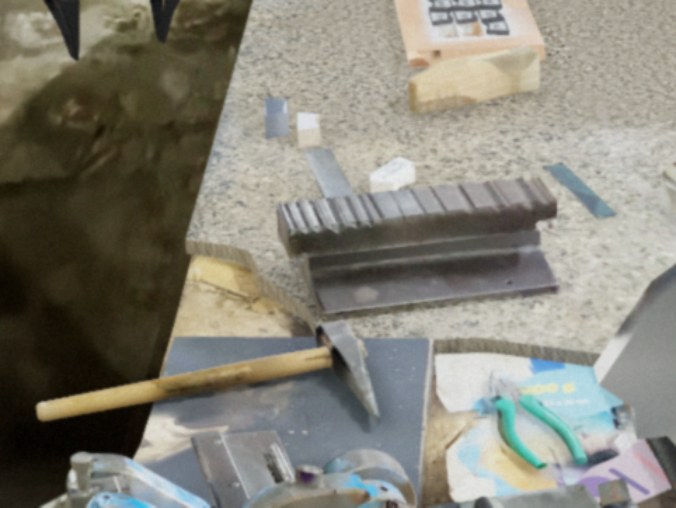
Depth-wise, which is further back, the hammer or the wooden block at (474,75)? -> In this photo, of the hammer and the wooden block at (474,75), the more distant one is the wooden block.
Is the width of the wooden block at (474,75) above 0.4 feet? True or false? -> False
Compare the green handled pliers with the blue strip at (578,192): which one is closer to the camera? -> Of the green handled pliers and the blue strip at (578,192), the shallower in depth is the green handled pliers.
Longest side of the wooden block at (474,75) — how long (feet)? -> The span of the wooden block at (474,75) along its longest direction is 0.5 feet.
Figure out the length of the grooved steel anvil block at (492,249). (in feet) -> Tip to tip, the grooved steel anvil block at (492,249) measures about 0.7 feet.
